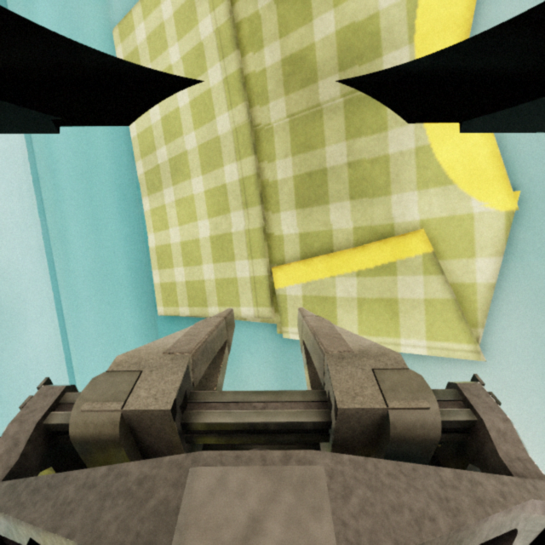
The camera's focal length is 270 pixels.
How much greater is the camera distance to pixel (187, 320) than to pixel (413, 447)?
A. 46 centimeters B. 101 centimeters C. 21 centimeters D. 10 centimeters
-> C.
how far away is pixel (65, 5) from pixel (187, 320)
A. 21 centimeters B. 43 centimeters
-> B.
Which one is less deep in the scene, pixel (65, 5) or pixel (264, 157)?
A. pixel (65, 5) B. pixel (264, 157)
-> B.
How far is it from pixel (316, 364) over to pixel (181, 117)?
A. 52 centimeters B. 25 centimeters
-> B.
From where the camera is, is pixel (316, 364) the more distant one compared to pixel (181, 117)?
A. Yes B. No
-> B.
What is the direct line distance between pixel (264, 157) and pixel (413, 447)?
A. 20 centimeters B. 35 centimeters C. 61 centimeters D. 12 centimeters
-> A.
